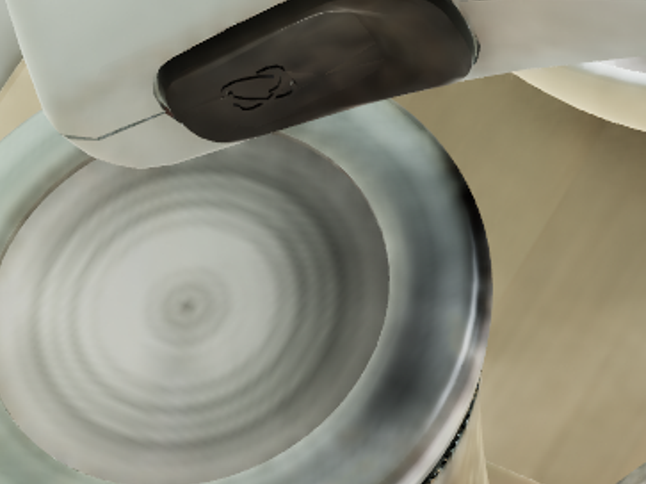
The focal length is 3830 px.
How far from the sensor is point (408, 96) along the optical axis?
0.659m

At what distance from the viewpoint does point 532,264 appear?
25.07 inches

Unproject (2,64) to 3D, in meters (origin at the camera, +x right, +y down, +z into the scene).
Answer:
(-0.057, -0.031, 0.682)

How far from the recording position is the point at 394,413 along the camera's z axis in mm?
396

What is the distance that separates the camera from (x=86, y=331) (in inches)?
16.11

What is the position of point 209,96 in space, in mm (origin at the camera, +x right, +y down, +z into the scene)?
(-11, -14, 366)

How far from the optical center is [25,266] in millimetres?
415

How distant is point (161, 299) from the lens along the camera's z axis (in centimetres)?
41.0

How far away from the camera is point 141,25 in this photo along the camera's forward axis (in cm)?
35.9

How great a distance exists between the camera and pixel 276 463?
39.5 centimetres

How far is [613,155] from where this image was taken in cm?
64.5
